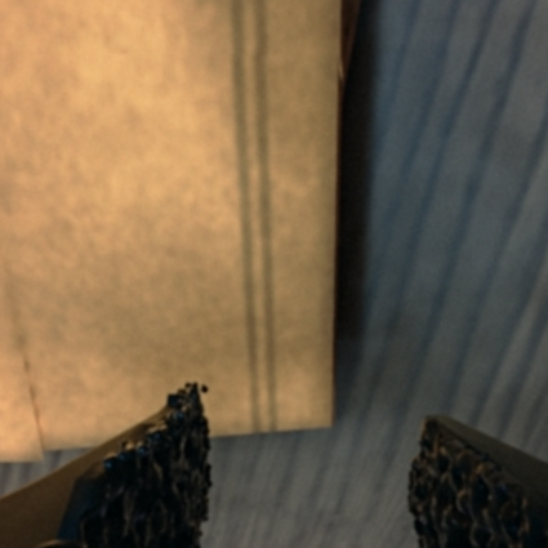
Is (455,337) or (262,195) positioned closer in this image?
(262,195)

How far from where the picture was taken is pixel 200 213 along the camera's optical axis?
0.340 ft

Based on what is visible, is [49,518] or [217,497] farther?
[217,497]

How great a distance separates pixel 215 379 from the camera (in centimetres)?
11.6

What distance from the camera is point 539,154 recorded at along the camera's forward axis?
11.2 cm

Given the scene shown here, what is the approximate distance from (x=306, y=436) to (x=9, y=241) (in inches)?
3.31

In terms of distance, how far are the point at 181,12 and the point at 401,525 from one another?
0.138 m

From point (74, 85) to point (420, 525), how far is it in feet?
0.303

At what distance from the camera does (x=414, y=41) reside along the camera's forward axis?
0.106 metres

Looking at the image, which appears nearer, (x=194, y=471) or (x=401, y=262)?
(x=194, y=471)

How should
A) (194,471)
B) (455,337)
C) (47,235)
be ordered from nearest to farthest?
(194,471), (47,235), (455,337)

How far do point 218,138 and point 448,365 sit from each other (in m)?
0.077

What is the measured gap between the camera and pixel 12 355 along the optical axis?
0.358 feet

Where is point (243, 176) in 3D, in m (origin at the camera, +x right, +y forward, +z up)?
(-0.006, 0.102, 0.018)

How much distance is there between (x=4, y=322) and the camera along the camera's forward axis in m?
0.107

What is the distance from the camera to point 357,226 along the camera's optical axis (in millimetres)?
119

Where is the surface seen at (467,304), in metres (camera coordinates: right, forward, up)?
(0.046, 0.124, -0.007)

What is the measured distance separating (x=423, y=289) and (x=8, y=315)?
8.9 cm

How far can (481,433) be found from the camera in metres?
0.068

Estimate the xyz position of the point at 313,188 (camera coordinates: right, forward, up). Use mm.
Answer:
(8, 104, 16)

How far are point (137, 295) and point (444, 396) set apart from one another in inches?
3.14

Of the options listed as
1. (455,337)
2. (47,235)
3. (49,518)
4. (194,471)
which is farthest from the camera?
(455,337)

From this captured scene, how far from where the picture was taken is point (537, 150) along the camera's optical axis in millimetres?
112
